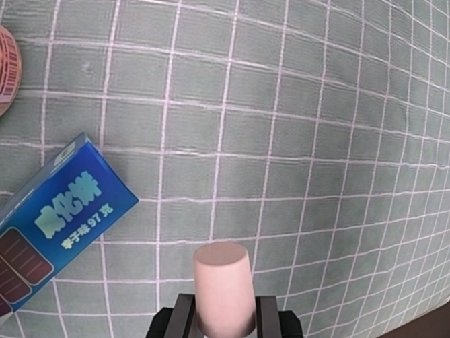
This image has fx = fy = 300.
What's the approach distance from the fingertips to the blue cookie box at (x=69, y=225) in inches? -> The blue cookie box at (x=69, y=225): 3.0 inches.
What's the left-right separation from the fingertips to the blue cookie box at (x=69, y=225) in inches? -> Roughly 4.2 inches left for the blue cookie box at (x=69, y=225).
